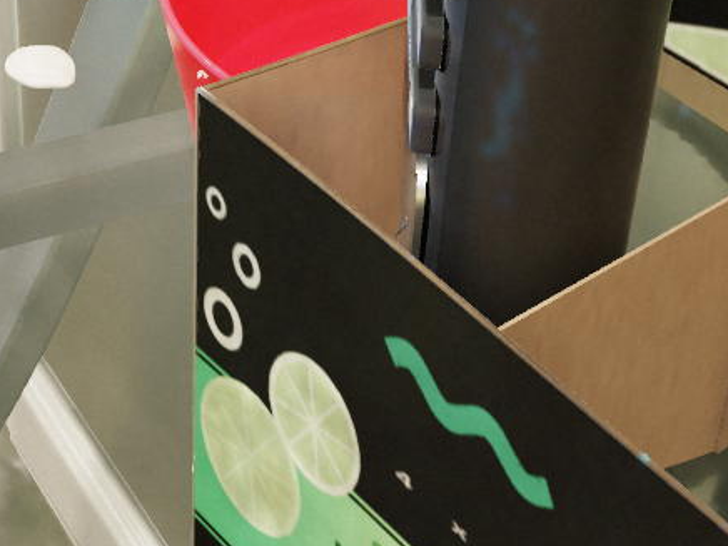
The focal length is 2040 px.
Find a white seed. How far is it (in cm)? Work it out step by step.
Location: (62, 74)
Edge pixels: (5, 66), (75, 66)
Size in the image = 75 - 5 = 70 px
Actual size ~ 1.6 cm
Distance = focal length * actual size / size in the image = 2040 * 1.6 / 70 = 46.6 cm
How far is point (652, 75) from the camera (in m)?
0.236
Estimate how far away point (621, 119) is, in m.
0.234
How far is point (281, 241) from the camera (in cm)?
25.5
